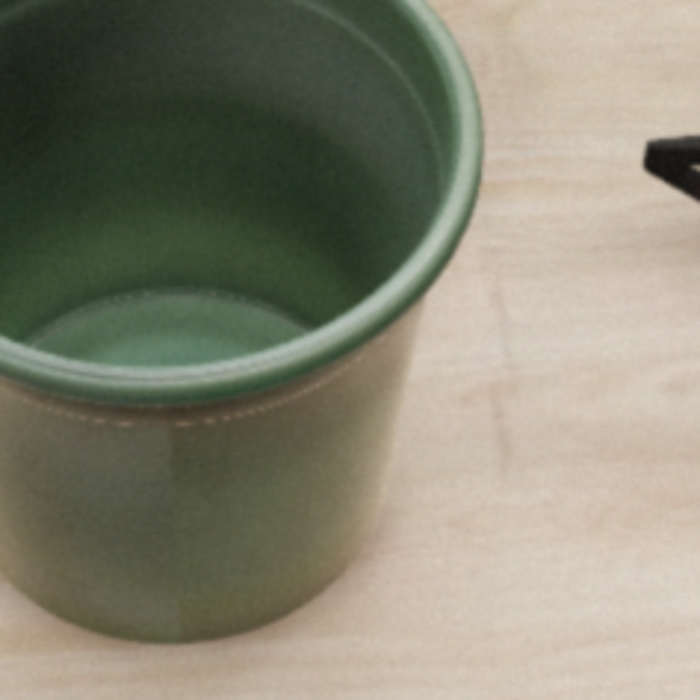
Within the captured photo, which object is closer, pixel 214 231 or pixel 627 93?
pixel 214 231

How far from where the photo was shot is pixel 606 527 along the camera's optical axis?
1086 millimetres

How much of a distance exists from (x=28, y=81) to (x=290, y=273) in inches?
5.67

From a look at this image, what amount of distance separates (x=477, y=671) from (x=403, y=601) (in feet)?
0.13

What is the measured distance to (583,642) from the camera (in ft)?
3.46

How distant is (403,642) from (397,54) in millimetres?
222

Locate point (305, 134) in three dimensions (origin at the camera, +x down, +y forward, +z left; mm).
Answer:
(-82, 1060, 17)

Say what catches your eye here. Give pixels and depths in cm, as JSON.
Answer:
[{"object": "green plastic container", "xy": [187, 208], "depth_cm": 110.9}]

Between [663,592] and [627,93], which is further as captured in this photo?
[627,93]

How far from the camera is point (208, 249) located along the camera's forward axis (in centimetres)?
112.5

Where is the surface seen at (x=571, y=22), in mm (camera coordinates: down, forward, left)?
(-147, 1248, -99)

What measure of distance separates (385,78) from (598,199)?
0.21m

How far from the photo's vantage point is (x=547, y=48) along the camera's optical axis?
123.8cm

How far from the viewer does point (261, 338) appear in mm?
1130

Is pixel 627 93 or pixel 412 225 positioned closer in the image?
pixel 412 225

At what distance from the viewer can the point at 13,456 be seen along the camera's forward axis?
3.140ft

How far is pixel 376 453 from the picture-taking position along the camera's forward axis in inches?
39.89

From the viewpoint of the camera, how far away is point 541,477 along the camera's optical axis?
1100 millimetres
